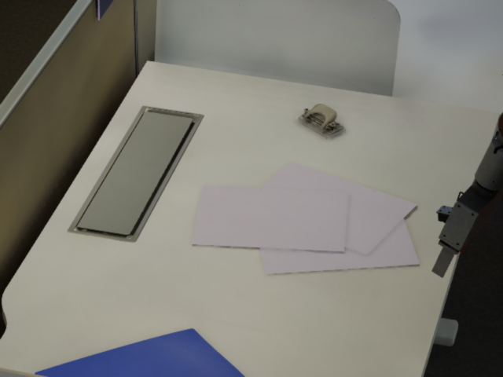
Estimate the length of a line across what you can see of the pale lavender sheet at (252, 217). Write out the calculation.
True size ≈ 29.7 cm
Edges: (196, 214), (346, 222)
Apparent size = √((346 − 196)² + (222 − 214)²) = 150 px
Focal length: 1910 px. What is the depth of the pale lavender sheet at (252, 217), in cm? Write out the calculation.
Distance from the camera = focal length × true size ÷ apparent size = 1910 × 29.7 ÷ 150 = 378.2 cm
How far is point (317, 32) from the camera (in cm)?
417.2
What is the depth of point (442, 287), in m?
3.598
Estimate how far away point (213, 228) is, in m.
3.744
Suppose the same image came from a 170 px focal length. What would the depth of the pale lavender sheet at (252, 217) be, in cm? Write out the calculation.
Distance from the camera = focal length × true size ÷ apparent size = 170 × 29.7 ÷ 150 = 33.7 cm
